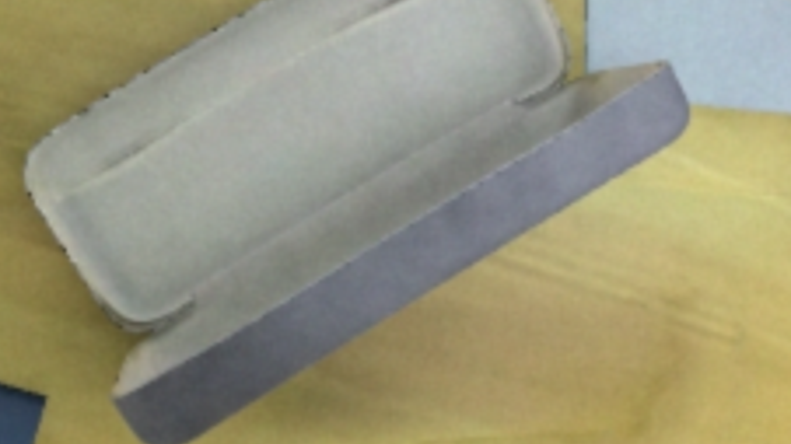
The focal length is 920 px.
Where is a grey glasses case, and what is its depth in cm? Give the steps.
Pixel: (152, 197)
Edges: (96, 300), (556, 15)
Size in the image = √((556 − 96)² + (300 − 15)²) = 541 px
True size ≈ 16.1 cm
Distance from the camera = focal length × true size / size in the image = 920 × 16.1 / 541 = 27.4 cm
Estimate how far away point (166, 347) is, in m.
0.25
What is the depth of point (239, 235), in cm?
26.7
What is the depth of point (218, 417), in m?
0.20
